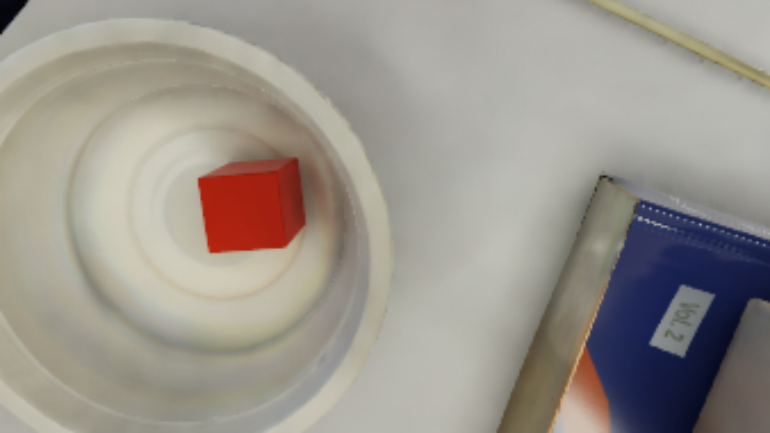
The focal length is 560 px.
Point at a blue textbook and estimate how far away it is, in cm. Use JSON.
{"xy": [654, 272], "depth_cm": 20.1}
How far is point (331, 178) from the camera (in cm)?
22.8
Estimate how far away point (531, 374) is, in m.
0.241
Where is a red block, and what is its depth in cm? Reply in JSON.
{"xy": [274, 213], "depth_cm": 20.3}
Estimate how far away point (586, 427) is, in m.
0.211
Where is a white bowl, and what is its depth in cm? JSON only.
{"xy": [58, 203], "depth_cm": 21.6}
